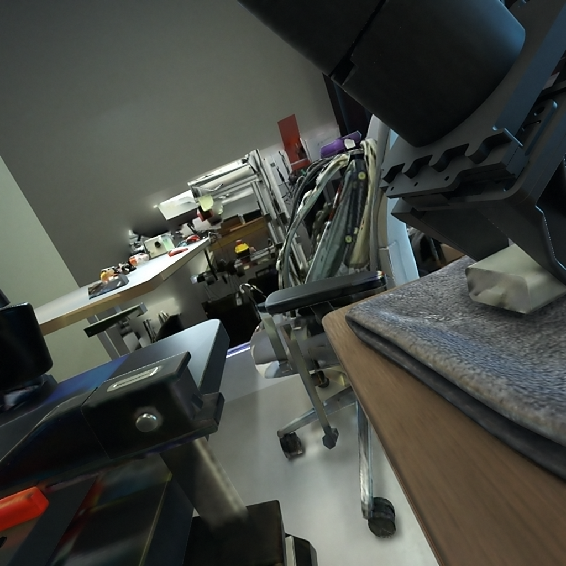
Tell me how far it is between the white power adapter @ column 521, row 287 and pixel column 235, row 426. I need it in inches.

53.3 inches

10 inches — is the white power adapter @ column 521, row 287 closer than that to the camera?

Yep

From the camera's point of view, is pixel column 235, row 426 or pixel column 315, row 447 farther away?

Pixel column 235, row 426

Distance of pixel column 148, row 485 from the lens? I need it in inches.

4.6 inches

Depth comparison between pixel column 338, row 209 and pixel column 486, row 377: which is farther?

Pixel column 338, row 209

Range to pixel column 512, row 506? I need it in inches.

4.1 inches

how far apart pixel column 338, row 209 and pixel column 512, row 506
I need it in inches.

27.5 inches

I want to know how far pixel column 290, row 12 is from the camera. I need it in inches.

4.4 inches

